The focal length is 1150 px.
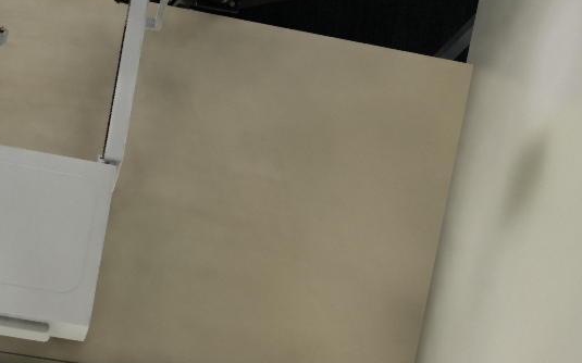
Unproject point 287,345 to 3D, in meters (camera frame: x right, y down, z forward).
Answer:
(-0.006, 0.300, 2.097)

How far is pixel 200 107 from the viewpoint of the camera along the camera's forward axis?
2.167 metres

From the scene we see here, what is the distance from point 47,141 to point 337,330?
0.639m

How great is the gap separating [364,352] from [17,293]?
68.3cm

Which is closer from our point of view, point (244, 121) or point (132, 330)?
point (132, 330)

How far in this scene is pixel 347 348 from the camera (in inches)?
83.44

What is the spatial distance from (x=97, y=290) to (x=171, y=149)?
0.299 meters

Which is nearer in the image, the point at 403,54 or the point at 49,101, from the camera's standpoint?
the point at 49,101

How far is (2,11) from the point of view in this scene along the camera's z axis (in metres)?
2.128

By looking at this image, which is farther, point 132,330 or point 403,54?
point 403,54

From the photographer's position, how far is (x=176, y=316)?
6.776 feet

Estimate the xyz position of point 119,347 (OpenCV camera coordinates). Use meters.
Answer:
(-0.307, 0.296, 2.030)

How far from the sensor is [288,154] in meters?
2.182

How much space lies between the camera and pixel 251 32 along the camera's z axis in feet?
7.297

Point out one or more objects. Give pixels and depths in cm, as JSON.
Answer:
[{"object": "white microwave", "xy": [10, 253], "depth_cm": 177.3}]

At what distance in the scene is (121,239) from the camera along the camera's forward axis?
2.076m

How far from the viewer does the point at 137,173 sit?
2111 mm

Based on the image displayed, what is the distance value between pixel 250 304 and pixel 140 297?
20.2 centimetres
